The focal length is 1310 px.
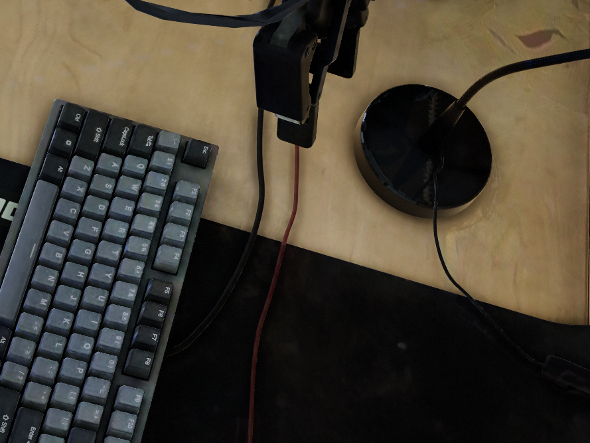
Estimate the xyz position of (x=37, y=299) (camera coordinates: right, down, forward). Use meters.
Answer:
(-0.182, 0.055, 0.933)

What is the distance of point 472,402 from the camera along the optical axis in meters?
1.04

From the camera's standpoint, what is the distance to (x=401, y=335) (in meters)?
1.04

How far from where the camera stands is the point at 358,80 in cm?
114.2

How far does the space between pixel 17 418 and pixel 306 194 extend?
31.1cm

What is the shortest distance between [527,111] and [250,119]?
10.41 inches

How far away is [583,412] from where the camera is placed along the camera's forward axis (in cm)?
104.9

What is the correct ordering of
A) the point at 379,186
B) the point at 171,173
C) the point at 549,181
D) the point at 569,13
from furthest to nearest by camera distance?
the point at 569,13, the point at 549,181, the point at 379,186, the point at 171,173

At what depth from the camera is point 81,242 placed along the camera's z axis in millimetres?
960

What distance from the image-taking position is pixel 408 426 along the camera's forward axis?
3.314 feet

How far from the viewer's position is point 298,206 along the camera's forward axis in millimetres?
1069

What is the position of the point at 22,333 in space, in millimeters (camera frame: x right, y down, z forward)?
(-190, 78, 922)

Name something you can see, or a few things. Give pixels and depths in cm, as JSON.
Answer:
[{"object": "black gooseneck microphone", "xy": [395, 167], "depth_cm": 108.8}, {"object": "black cable", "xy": [259, 137], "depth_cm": 107.6}, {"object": "black cord", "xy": [488, 317], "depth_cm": 105.6}]

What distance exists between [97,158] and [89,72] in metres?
0.09

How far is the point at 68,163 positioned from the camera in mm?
1006

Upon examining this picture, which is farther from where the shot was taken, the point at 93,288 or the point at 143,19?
the point at 143,19

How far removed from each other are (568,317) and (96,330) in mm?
407

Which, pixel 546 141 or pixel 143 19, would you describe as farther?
pixel 546 141
